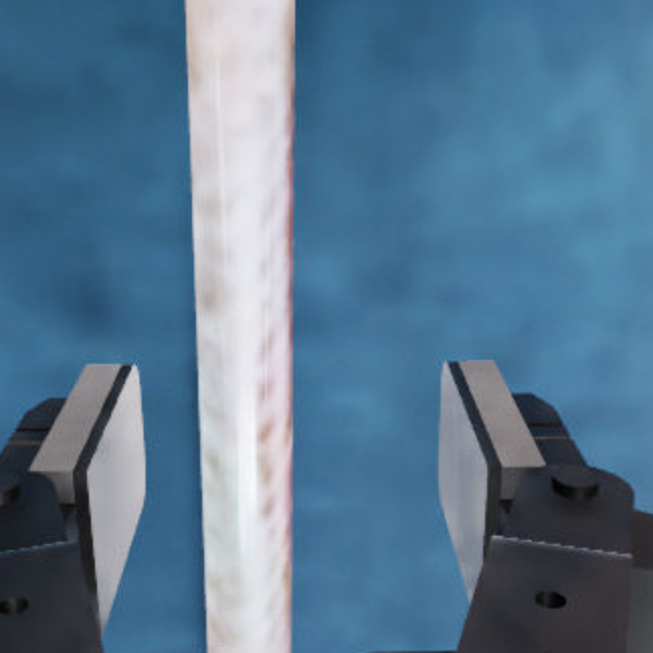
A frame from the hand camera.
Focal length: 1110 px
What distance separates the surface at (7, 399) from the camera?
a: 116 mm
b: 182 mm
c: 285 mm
b
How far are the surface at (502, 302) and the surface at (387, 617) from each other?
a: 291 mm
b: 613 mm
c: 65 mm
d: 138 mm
c
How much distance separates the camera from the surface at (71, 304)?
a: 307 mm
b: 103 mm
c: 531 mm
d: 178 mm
d
